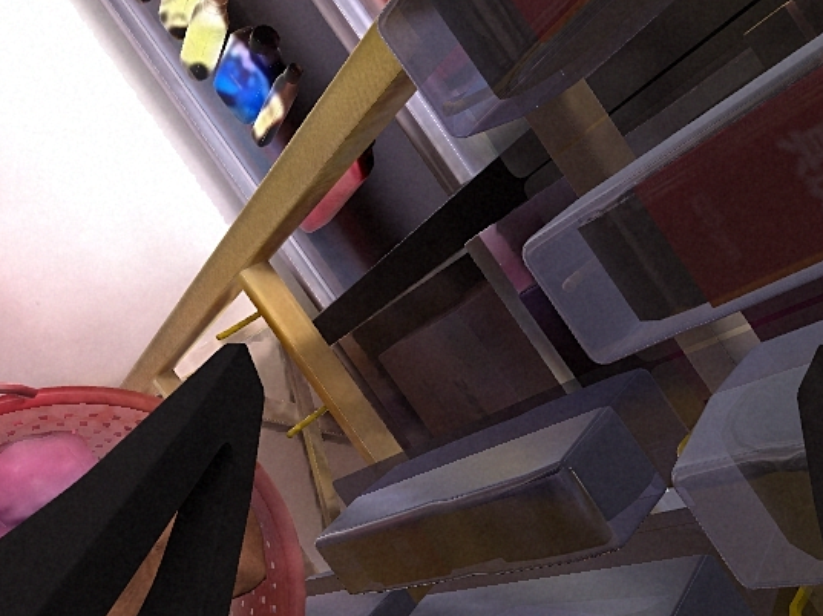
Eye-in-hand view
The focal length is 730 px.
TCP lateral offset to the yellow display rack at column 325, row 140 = Left: 4 inches
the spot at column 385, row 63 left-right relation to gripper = Left
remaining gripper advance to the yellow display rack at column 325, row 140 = 9 inches
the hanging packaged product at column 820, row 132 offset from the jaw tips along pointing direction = 2 inches
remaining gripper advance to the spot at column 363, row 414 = 9 inches
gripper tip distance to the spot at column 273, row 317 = 17 inches
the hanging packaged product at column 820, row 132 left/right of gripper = Right
